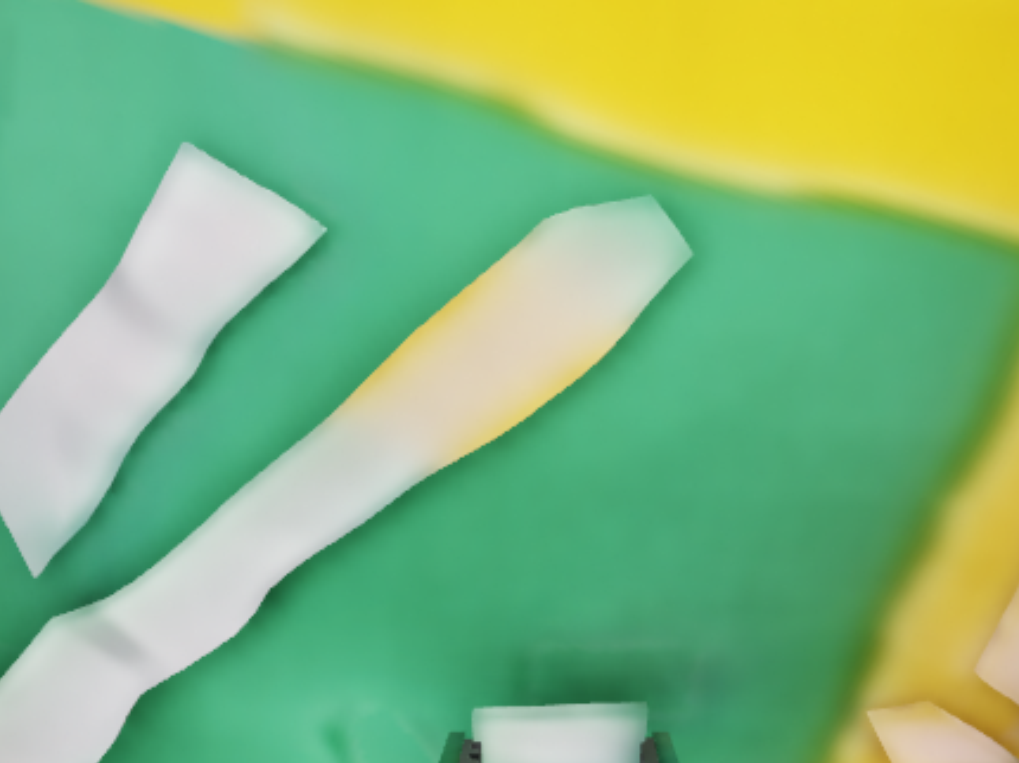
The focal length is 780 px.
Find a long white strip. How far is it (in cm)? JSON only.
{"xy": [347, 467], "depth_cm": 16.3}
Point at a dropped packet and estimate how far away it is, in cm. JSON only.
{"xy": [546, 747], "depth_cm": 17.1}
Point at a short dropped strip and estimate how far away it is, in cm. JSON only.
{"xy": [235, 242], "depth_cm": 14.7}
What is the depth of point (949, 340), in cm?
15.8
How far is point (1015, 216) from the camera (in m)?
0.148
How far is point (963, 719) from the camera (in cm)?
19.8
